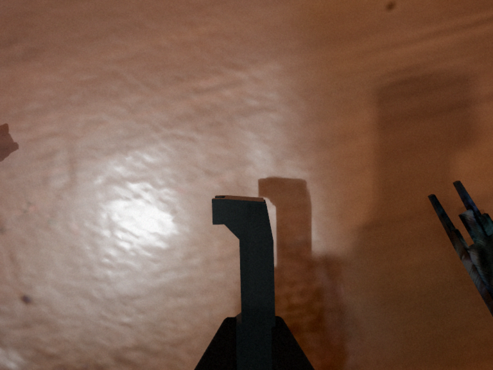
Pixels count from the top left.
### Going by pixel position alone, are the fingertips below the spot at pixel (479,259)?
yes

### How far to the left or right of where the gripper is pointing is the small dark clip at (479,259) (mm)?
77mm to the right

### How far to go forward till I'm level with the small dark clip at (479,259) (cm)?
2.7cm

